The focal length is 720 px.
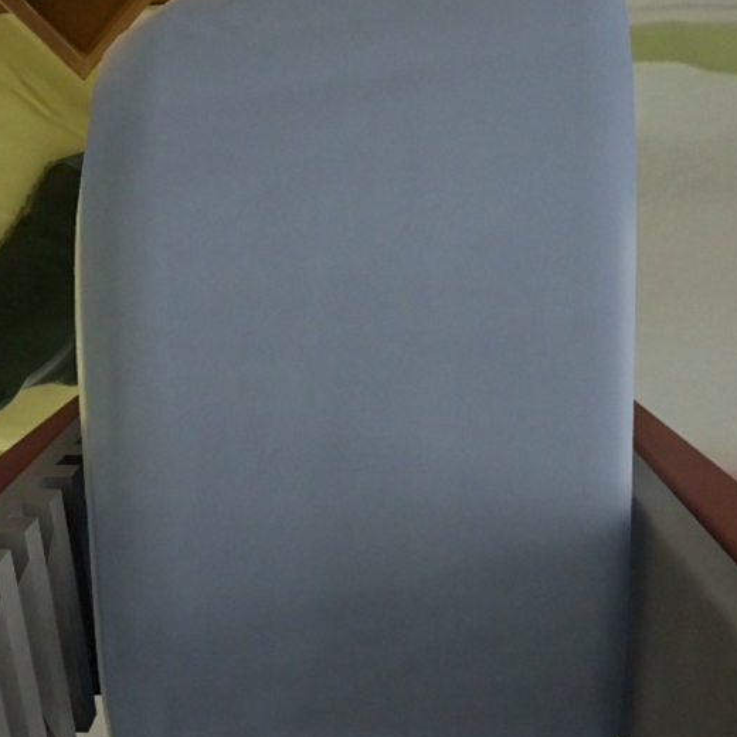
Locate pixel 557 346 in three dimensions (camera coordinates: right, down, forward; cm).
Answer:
(1.2, -0.1, 4.7)

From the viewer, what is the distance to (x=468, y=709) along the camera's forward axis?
0.049 metres

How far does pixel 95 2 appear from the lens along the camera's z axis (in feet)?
0.969

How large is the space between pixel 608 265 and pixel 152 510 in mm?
34

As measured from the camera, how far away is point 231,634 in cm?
4.8

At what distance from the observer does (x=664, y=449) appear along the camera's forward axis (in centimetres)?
5.7

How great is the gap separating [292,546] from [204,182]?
2.5 centimetres

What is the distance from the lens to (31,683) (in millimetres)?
44

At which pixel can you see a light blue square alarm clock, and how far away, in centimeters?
[454,170], 4.7 centimeters

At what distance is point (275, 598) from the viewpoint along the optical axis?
4.8 cm

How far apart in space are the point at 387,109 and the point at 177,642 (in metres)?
0.038

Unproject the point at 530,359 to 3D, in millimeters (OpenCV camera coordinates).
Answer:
(10, -1, 47)

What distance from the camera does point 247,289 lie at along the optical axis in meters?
0.047

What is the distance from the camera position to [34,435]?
6.0cm

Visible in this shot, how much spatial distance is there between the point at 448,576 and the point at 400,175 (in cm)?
2.6
